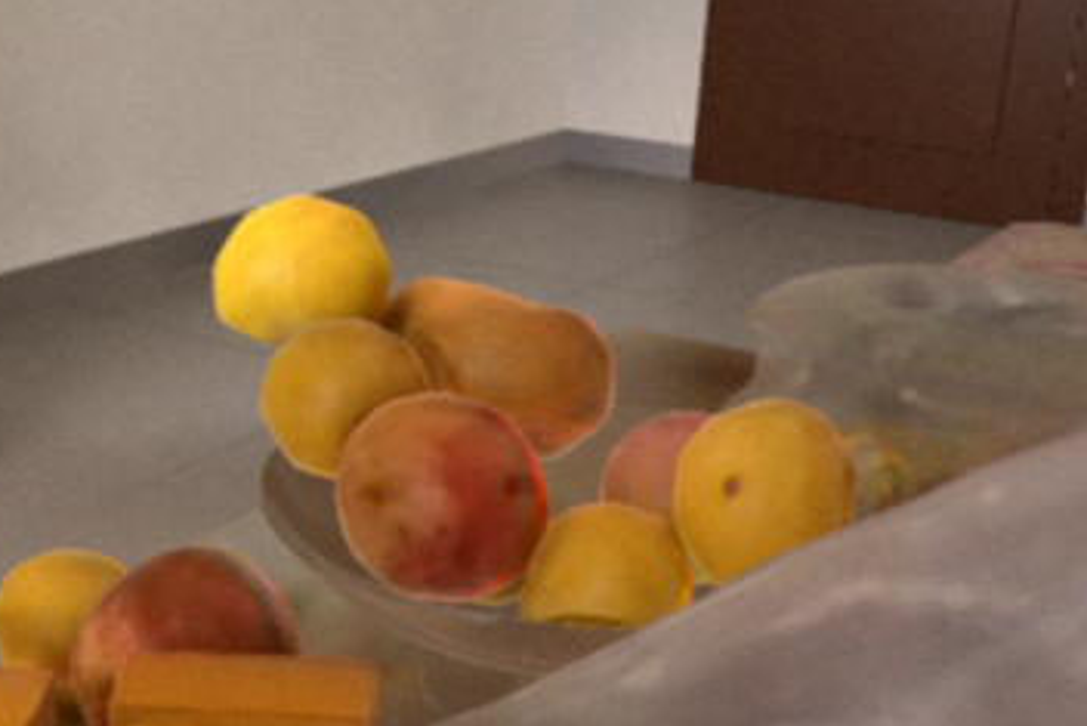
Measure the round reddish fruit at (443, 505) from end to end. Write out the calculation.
Real span ≈ 8.6 cm
Edge pixels: (443, 393), (443, 602)
Span in pixels = 602 − 393 = 209 px
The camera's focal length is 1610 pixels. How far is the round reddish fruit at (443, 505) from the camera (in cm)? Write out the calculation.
Depth = focal length × real span / span in pixels = 1610 × 8.6 / 209 = 66.2 cm
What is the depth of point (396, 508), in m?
0.639
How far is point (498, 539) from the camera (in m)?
0.644
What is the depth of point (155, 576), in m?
0.624
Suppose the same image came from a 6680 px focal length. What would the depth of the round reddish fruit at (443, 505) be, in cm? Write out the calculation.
Depth = focal length × real span / span in pixels = 6680 × 8.6 / 209 = 274.9 cm
